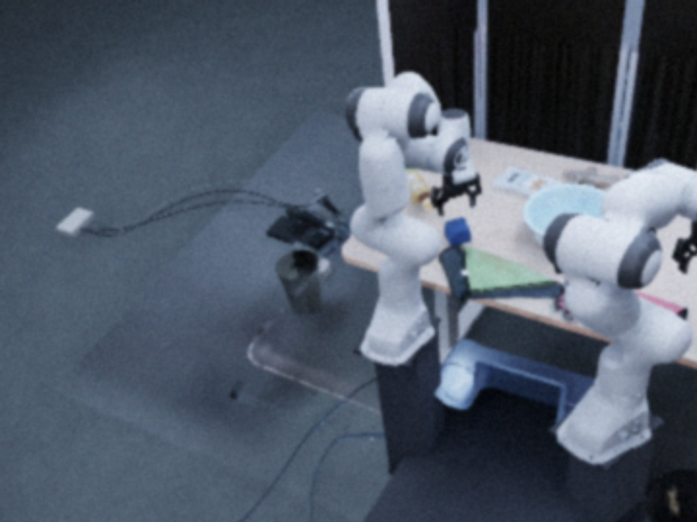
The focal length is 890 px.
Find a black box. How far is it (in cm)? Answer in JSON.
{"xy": [303, 231], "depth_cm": 395.4}
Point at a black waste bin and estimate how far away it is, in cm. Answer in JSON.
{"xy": [692, 521], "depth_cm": 259.4}
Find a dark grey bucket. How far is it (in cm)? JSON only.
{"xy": [298, 268], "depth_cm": 362.2}
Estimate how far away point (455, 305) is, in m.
3.196
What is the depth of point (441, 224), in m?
2.790
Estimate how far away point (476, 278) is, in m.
2.578
